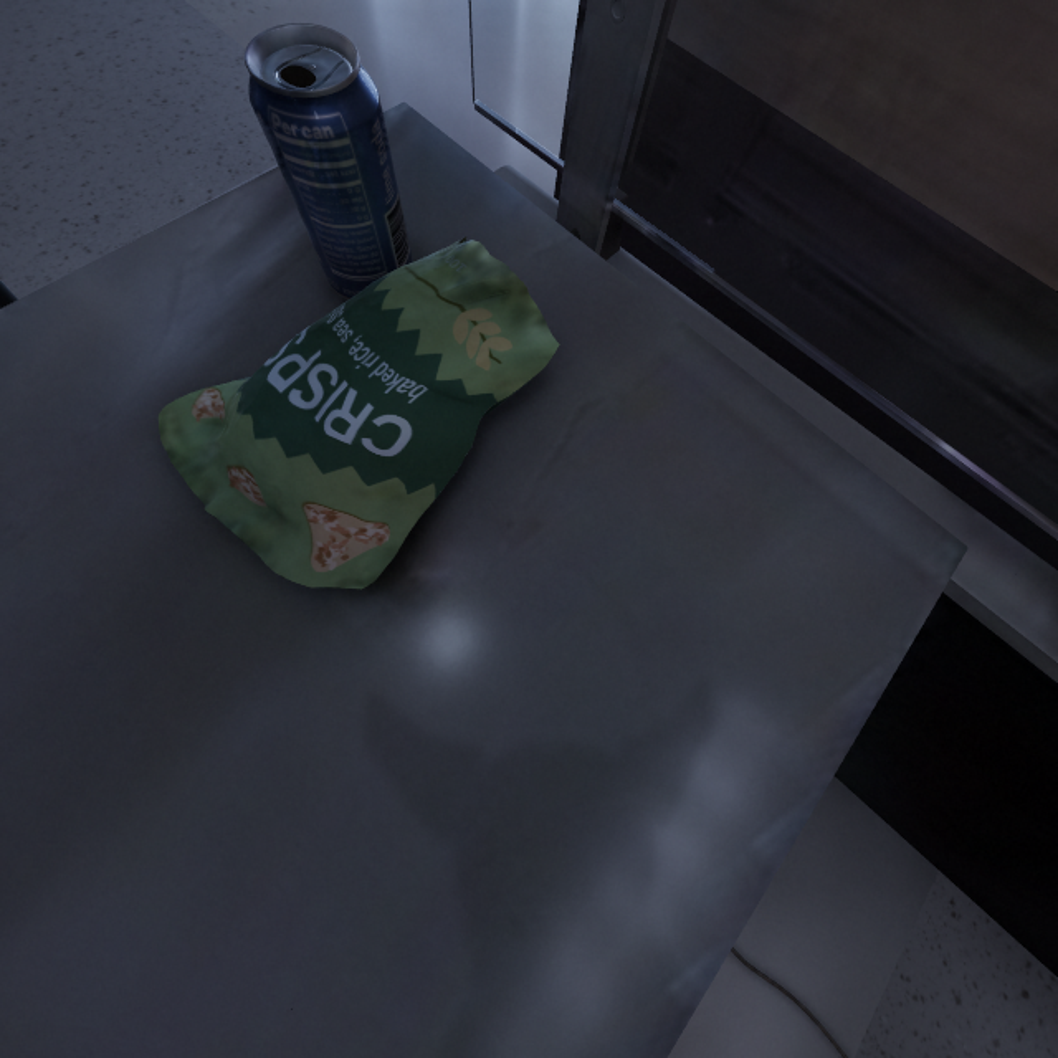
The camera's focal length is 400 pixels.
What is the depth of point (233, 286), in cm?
29.8
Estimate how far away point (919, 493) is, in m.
0.391
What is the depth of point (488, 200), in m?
0.344
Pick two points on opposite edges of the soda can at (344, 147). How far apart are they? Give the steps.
True size ≈ 6.4 cm
Endpoints: (282, 174), (386, 130)
Apparent size = √((386 - 282)² + (174 - 130)²) = 113 px
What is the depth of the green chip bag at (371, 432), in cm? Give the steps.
True size ≈ 22.9 cm
Endpoints: (222, 522), (548, 327)
Apparent size = √((548 - 222)² + (522 - 327)²) = 380 px
Depth = focal length × true size / apparent size = 400 × 22.9 / 380 = 24.1 cm
